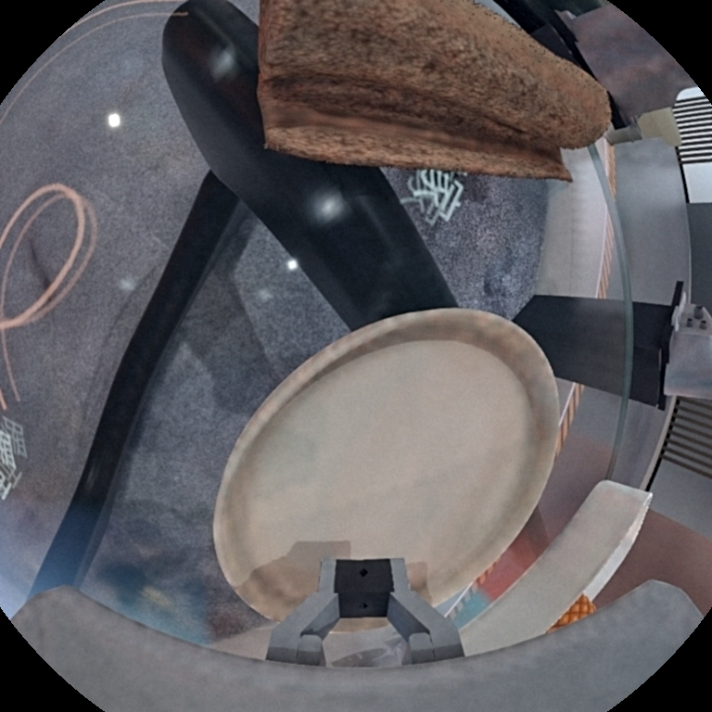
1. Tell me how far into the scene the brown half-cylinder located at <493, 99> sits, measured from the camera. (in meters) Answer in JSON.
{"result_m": 0.089}
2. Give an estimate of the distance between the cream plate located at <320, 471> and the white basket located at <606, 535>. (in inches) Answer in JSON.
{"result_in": 12.8}
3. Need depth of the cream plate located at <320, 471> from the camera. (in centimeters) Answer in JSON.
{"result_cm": 11.9}
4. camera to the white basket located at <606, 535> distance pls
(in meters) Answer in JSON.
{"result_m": 0.199}
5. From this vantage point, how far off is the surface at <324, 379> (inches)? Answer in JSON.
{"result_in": 4.4}
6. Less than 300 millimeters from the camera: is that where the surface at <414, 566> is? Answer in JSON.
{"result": true}
